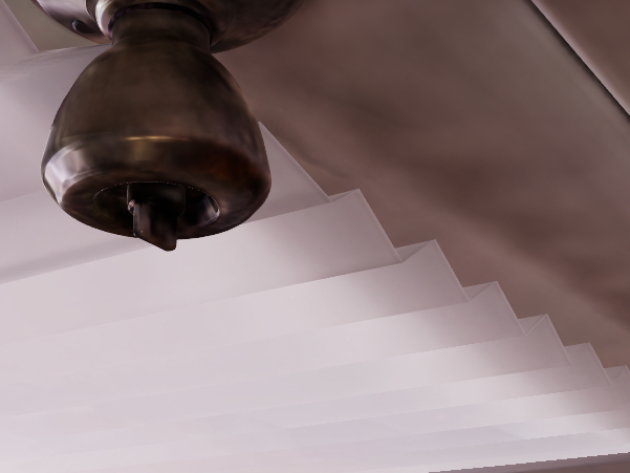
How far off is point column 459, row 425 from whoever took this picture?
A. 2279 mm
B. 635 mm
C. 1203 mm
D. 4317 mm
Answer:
B
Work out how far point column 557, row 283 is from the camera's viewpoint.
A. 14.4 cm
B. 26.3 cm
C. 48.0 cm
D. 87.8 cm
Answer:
C
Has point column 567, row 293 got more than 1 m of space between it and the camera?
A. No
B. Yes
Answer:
A
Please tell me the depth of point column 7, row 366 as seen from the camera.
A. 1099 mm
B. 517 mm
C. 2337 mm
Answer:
B
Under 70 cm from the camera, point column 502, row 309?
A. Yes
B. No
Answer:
A
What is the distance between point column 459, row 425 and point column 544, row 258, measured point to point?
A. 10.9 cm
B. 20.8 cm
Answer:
B
